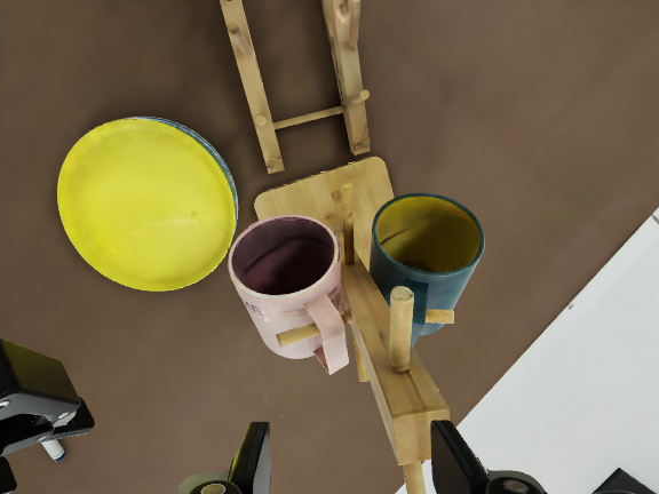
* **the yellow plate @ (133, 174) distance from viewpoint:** 431 mm
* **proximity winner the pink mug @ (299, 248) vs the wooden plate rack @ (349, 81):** The pink mug
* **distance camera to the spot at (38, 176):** 445 mm
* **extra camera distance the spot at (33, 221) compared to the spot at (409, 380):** 261 mm
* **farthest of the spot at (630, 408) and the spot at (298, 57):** The spot at (630, 408)
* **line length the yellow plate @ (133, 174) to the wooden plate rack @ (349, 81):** 246 mm
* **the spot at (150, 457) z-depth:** 553 mm
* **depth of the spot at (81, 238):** 441 mm
